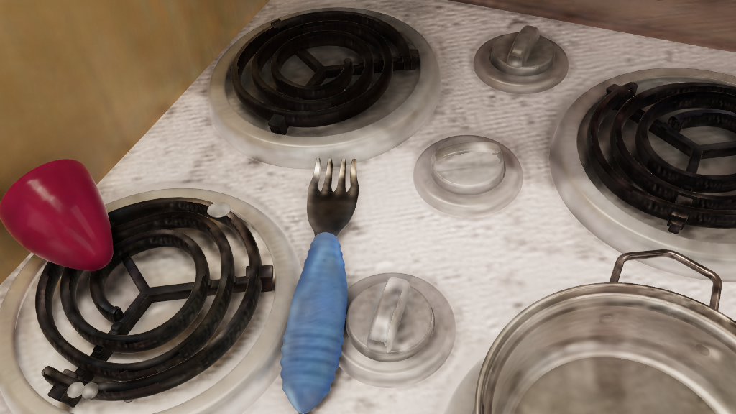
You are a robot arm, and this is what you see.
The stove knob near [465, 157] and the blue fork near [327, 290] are 9.7 centimeters apart.
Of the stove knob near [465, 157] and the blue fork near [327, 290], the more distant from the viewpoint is the stove knob.
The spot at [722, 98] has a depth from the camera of 33.6 centimeters.
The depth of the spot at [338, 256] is 29.3 centimeters.
